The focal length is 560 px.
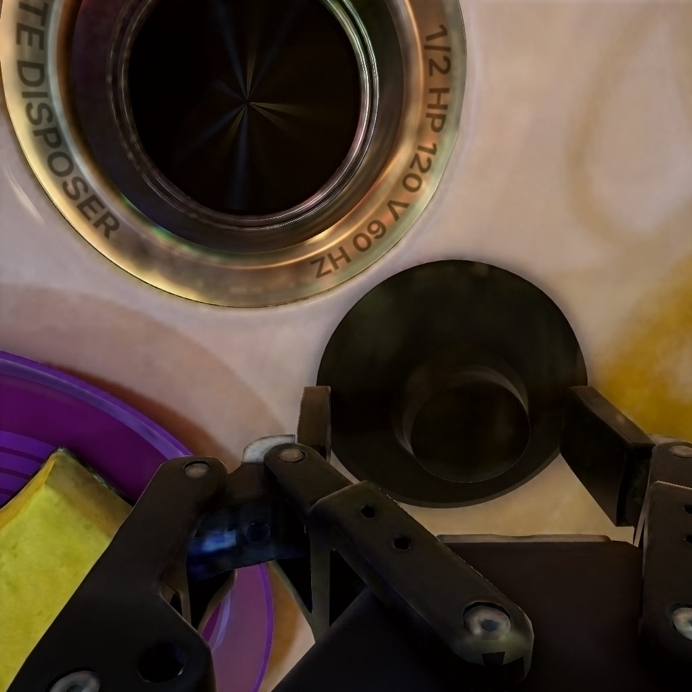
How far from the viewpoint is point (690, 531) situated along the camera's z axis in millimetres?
88

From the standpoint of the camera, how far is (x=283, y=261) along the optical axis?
0.162 meters

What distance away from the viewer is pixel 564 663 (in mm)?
71

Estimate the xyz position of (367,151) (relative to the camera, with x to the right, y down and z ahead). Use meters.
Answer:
(0.007, -0.066, 0.190)

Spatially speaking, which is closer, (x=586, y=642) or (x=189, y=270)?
(x=586, y=642)

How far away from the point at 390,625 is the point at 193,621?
1.78 inches

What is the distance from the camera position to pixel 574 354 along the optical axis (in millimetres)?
168

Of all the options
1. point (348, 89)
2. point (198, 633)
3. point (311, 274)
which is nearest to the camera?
point (198, 633)

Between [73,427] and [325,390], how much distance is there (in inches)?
3.06

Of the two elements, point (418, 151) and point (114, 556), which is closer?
point (114, 556)

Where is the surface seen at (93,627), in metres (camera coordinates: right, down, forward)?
(-0.033, 0.037, 0.074)

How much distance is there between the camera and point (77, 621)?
75 mm

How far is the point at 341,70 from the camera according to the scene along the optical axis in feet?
0.610

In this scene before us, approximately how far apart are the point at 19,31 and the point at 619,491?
0.179 metres

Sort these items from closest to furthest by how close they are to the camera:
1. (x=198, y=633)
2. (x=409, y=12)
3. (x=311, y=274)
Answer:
(x=198, y=633) < (x=409, y=12) < (x=311, y=274)

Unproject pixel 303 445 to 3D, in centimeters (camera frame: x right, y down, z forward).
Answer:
(-0.9, 2.1, 12.0)

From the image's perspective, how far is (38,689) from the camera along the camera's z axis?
6.5 cm

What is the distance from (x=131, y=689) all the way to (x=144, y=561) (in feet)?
0.077

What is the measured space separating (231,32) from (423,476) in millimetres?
154

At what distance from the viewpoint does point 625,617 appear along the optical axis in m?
0.078

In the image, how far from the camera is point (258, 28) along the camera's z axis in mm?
181

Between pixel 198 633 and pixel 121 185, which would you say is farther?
pixel 121 185

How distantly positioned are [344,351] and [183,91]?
10.4 cm
